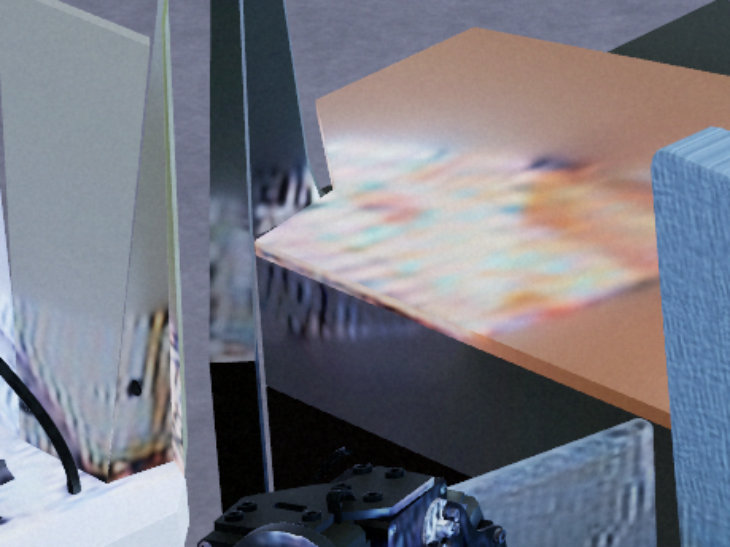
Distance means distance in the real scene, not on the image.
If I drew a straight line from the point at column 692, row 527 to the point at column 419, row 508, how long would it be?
approximately 0.28 metres
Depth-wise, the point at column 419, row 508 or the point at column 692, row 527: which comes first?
the point at column 419, row 508
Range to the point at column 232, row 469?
approximately 2.27 metres
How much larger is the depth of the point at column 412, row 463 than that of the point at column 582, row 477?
approximately 0.45 metres
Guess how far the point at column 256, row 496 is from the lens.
approximately 1.40 metres
